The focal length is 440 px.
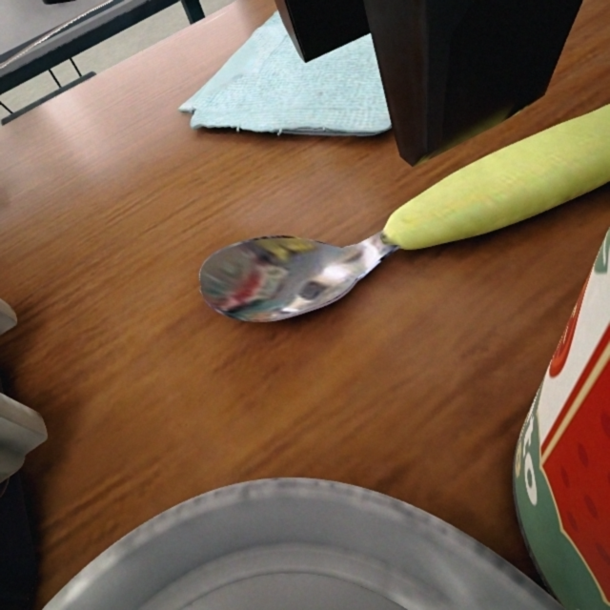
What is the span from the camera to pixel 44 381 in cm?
13.8

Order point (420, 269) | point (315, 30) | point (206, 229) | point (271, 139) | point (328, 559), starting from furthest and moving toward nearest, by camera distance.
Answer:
1. point (271, 139)
2. point (206, 229)
3. point (420, 269)
4. point (315, 30)
5. point (328, 559)

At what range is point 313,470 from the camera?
10.2 cm

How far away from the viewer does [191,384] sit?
0.12 metres

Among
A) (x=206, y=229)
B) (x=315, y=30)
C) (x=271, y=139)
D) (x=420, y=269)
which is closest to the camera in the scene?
(x=315, y=30)

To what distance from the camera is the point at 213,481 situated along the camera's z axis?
10.6 centimetres

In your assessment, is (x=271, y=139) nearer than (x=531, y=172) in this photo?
No

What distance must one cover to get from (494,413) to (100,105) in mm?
256

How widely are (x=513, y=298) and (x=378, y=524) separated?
89 mm

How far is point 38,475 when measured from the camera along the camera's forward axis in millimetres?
119

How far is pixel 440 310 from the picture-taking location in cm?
11.9

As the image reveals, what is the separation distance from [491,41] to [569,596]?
0.08 m

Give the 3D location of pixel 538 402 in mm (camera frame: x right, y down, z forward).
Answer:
(37, 15, 69)

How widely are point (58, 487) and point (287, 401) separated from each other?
64mm

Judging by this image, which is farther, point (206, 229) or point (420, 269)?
point (206, 229)

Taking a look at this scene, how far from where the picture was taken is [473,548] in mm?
40

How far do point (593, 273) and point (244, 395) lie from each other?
0.09 metres

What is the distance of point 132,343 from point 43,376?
1.19 inches

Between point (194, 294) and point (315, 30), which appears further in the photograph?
point (194, 294)

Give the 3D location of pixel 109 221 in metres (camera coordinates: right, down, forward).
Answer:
(-0.080, -0.034, 0.180)

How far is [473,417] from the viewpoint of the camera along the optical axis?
0.329ft

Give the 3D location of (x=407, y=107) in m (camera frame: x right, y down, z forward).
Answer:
(0.016, -0.031, 0.069)

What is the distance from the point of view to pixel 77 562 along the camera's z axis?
0.10 m
